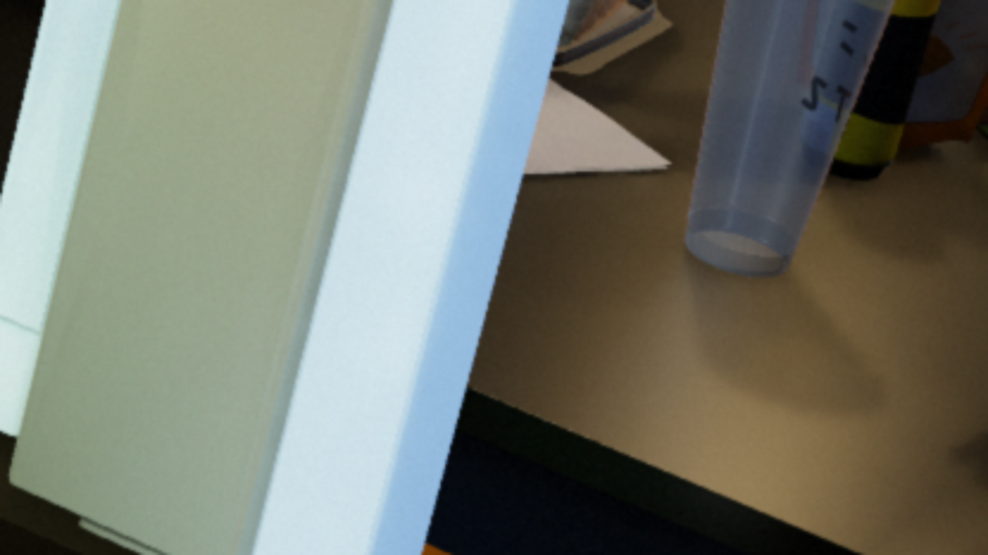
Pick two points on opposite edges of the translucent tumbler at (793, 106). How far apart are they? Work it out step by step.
True size: about 7.7 cm
Edge pixels: (709, 91), (849, 117)
Size in pixels = sqrt((849 - 709)^2 + (117 - 91)^2) = 142 px
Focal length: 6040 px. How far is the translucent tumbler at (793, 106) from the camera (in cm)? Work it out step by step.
Depth = focal length * true size / size in pixels = 6040 * 7.7 / 142 = 327.5 cm
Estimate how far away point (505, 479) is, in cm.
310.8
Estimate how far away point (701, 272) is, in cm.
328.7
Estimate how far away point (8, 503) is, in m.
2.289
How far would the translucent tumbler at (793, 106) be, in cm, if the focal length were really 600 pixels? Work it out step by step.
Depth = focal length * true size / size in pixels = 600 * 7.7 / 142 = 32.5 cm
